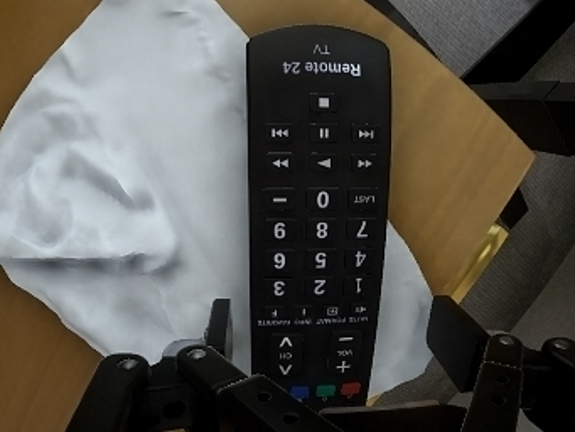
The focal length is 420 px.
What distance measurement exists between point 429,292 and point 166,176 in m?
0.118

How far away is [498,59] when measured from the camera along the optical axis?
2.620 feet

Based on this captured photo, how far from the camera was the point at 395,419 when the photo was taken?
85 millimetres

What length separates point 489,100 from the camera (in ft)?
2.048

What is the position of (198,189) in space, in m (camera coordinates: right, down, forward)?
(-0.034, -0.010, 0.157)

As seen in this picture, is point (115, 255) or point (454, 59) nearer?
point (115, 255)

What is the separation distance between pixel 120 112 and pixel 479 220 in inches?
6.13

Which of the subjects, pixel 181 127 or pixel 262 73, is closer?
pixel 262 73

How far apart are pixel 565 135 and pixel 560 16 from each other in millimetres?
539

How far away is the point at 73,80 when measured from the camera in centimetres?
14.2

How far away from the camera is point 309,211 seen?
0.470 ft

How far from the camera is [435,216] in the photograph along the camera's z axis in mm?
173

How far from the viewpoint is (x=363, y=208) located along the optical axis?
14.4 cm

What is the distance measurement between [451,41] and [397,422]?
98.4 cm

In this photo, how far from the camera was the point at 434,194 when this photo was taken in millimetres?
170

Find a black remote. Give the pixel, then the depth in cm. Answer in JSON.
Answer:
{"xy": [311, 226], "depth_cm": 14.3}

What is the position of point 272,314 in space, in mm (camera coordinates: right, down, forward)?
(-5, 36, 150)

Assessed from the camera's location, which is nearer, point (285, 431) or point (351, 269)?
point (285, 431)
